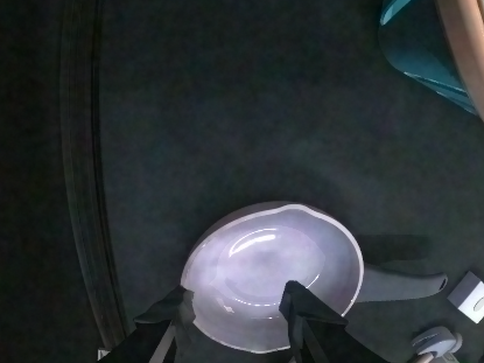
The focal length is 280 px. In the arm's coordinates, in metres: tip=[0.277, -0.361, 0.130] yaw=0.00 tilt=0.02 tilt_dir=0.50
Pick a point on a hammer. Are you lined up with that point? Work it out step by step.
Hammer: pixel (447, 340)
Where the gripper would land: (235, 226)
Gap right in the image ≈ 0.218 m
Gap up in the image ≈ -0.145 m
Image right, in the arm's axes = (cos(yaw), sin(yaw)) = (cos(0.00), sin(0.00)) = (1.000, 0.000)
Image up, in the arm's axes = (-sin(yaw), cos(yaw)) = (0.000, 1.000)
Move = gap right × image right + gap up × image up = 0.218 × (1.000, 0.000) + (-0.145) × (0.000, 1.000) = (0.218, -0.145) m
Target = tip + move = (0.277, -0.361) + (0.218, -0.145) = (0.495, -0.506) m
Length of the move = √(0.218² + (-0.145)²) = 0.262 m
Lined up (within 0.02 m)? 0.262 ≥ 0.02, so no
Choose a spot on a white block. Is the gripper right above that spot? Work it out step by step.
White block: pixel (470, 293)
Where the gripper would land: (235, 226)
Gap right in the image ≈ 0.228 m
Gap up in the image ≈ -0.089 m
Image right, in the arm's axes = (cos(yaw), sin(yaw)) = (cos(0.00), sin(0.00)) = (1.000, 0.000)
Image up, in the arm's axes = (-sin(yaw), cos(yaw)) = (0.000, 1.000)
Move = gap right × image right + gap up × image up = 0.228 × (1.000, 0.000) + (-0.089) × (0.000, 1.000) = (0.228, -0.089) m
Target = tip + move = (0.277, -0.361) + (0.228, -0.089) = (0.505, -0.450) m
Length of the move = √(0.228² + (-0.089)²) = 0.245 m
Lined up (within 0.02 m)? 0.245 ≥ 0.02, so no
